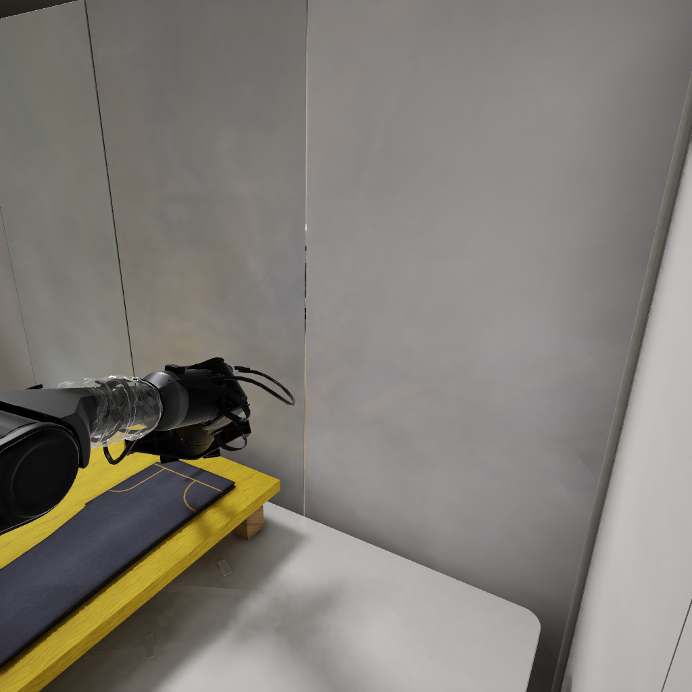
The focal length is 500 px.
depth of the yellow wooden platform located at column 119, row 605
57.7 cm
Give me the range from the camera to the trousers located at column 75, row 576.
60.4 cm
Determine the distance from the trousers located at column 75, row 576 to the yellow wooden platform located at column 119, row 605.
7.3 cm
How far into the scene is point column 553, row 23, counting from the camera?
52.7 cm
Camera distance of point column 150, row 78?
77.5 cm
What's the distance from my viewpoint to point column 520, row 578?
73.7 cm
